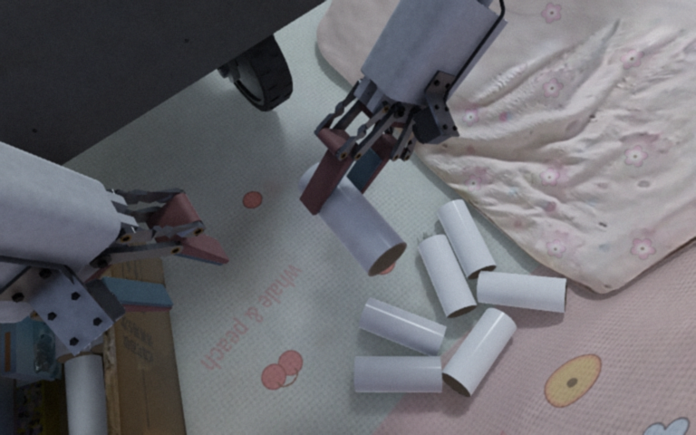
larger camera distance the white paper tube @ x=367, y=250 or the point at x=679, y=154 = The point at x=679, y=154
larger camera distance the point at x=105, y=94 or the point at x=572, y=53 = The point at x=572, y=53
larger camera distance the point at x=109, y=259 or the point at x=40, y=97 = The point at x=40, y=97
